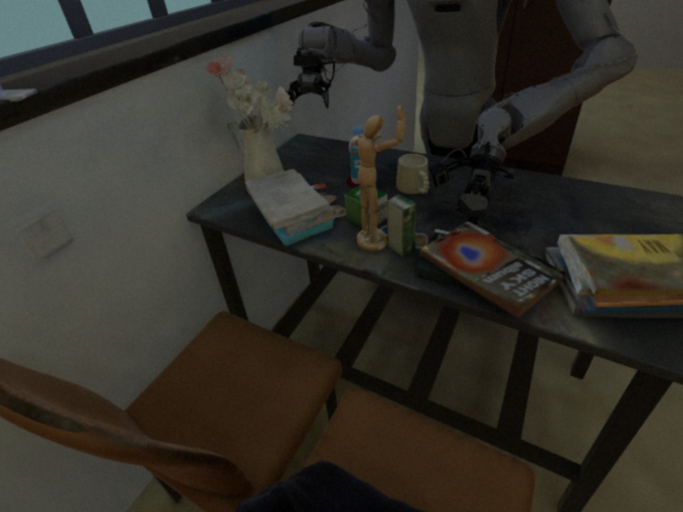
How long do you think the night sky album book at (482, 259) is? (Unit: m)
approx. 0.235 m
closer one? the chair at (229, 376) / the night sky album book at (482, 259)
the night sky album book
